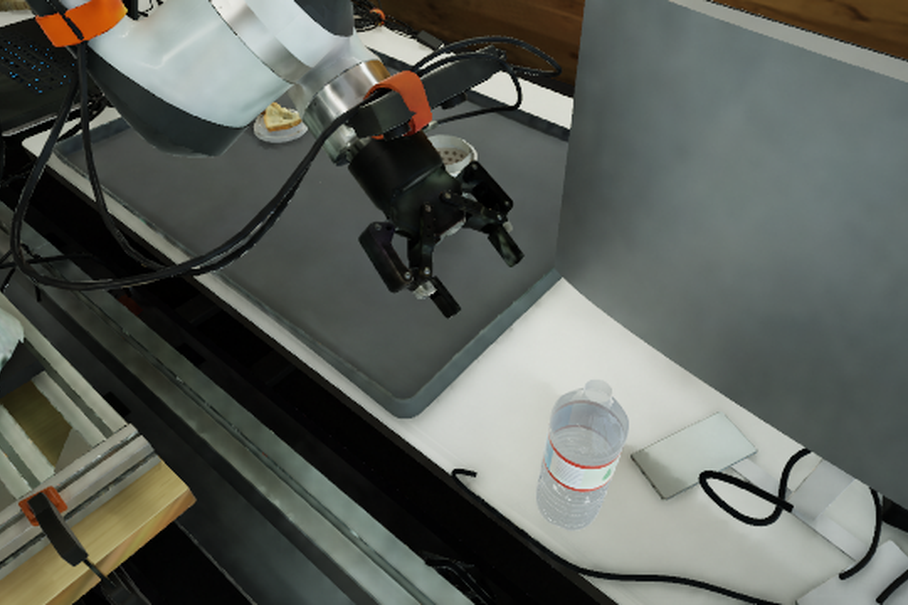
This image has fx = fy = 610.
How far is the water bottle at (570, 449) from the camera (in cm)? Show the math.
Physical size ~ 6.2 cm
Opposite edges: (545, 440), (615, 466)
Size in the image = sqrt((615 - 545)**2 + (466 - 440)**2) = 75 px
Distance = focal length * physical size / size in the image = 610 * 6.2 / 75 = 50.4 cm
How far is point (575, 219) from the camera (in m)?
0.629
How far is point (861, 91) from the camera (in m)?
0.365
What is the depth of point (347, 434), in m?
1.515
